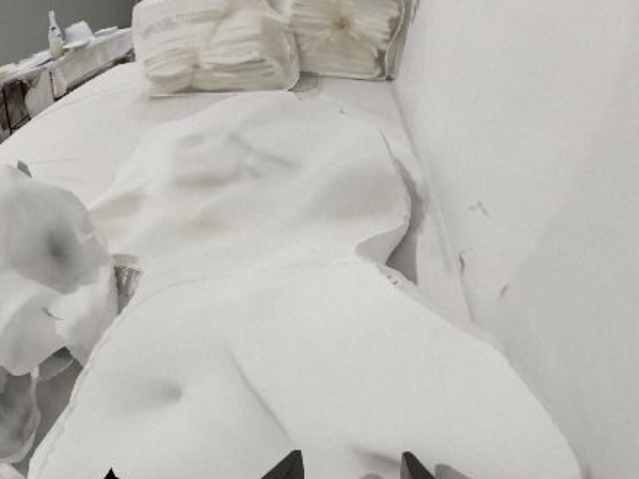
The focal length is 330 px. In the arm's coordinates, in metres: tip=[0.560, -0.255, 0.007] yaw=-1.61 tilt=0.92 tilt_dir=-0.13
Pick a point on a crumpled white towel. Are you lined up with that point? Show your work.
Crumpled white towel: at (10, 286)
Going straight down, the gripper lands at: (344, 471)
Offset right in the image ≈ -0.227 m
Offset up in the image ≈ 0.050 m
Image right, in the arm's axes = (cos(yaw), sin(yaw)) = (cos(-1.61), sin(-1.61)) = (-0.039, -0.999)
Image up, in the arm's axes = (-sin(yaw), cos(yaw)) = (0.999, -0.039)
Move = offset right × image right + offset up × image up = -0.227 × (-0.039, -0.999) + 0.050 × (0.999, -0.039) = (0.059, 0.225) m
Goal = tip + move = (0.560, -0.255) + (0.059, 0.225) = (0.619, -0.030) m
Length of the move = √(0.059² + 0.225²) = 0.233 m
Lined up (within 0.02 m)? 0.233 ≥ 0.02, so no
